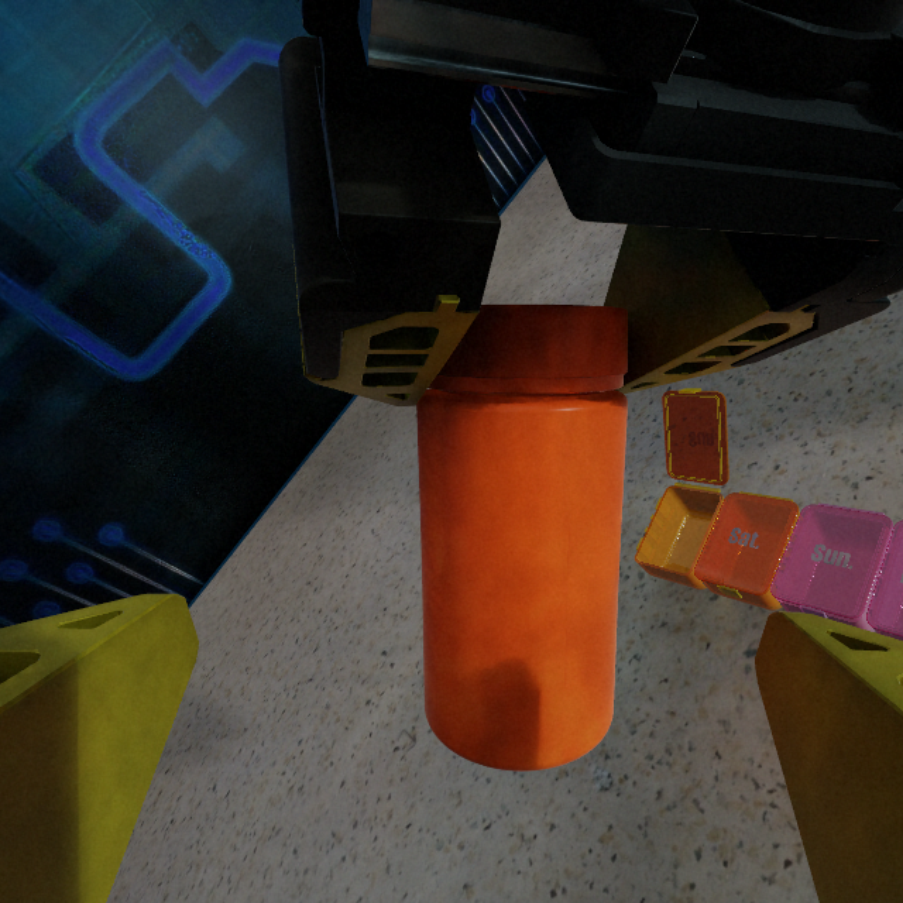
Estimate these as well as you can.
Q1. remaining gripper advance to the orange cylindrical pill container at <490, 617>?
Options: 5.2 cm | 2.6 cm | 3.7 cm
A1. 2.6 cm

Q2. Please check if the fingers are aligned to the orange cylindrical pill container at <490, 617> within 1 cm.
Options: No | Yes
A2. No

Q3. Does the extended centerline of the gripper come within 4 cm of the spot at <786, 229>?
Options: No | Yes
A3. No

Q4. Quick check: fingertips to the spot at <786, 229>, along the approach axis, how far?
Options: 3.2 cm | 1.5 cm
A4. 1.5 cm

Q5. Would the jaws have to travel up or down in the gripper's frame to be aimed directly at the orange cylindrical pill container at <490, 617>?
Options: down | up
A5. down

